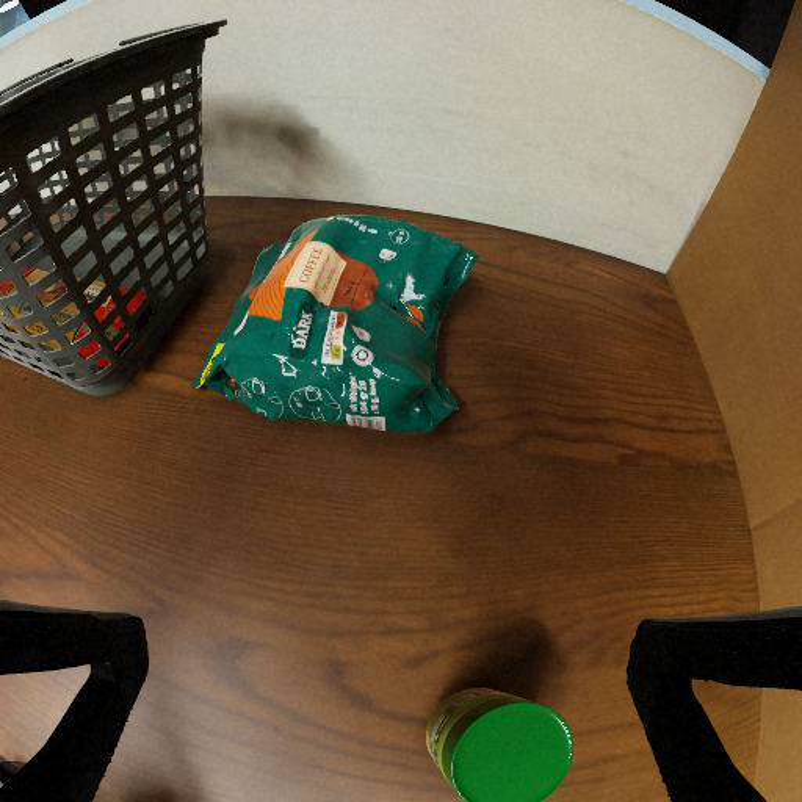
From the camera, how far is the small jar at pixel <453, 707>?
7.4 inches

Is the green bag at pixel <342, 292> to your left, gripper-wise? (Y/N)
Y

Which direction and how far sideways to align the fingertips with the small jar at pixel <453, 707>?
right: 1.4 inches

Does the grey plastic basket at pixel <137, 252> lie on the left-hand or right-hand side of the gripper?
left

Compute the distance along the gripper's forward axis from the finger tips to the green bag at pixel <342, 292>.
9.9 inches

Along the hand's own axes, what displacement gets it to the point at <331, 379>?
left: 1.7 inches; up: 3.4 inches; forward: 8.1 inches

